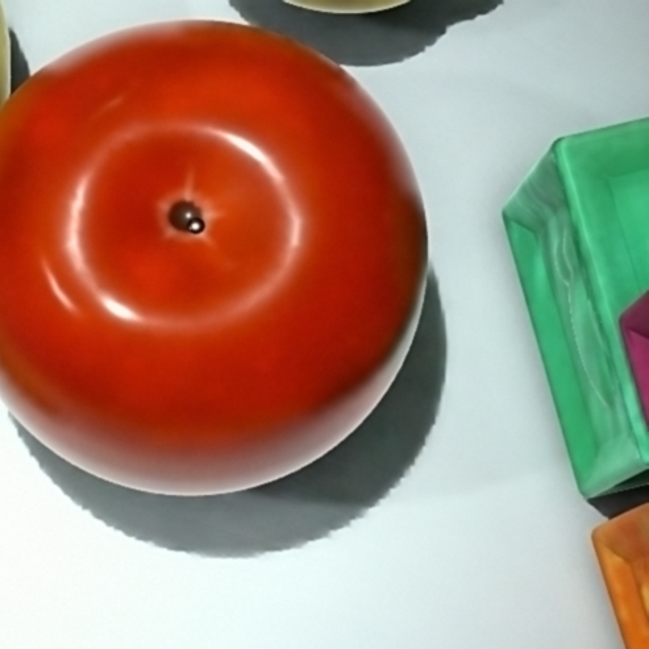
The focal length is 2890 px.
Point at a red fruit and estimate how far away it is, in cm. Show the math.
Position in the image: (196, 204)
Opposite edges: (188, 20), (188, 494)
Size in the image = 494 - 20 = 474 px
Actual size ≈ 7.3 cm
Distance = focal length * actual size / size in the image = 2890 * 7.3 / 474 = 44.5 cm
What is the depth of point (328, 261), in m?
0.43
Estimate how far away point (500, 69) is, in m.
0.51
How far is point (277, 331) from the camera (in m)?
0.43
